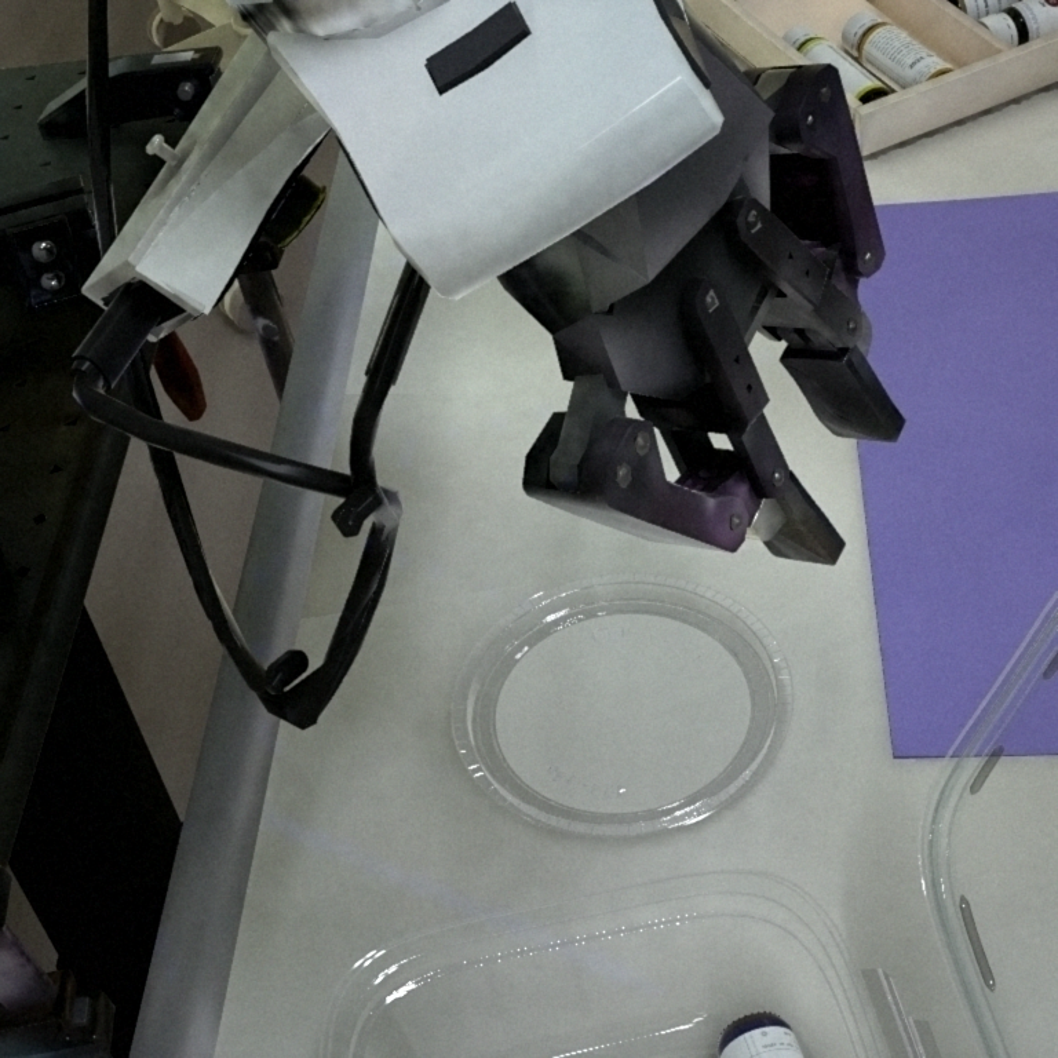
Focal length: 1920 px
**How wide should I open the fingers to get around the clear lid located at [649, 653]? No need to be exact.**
12 centimetres.

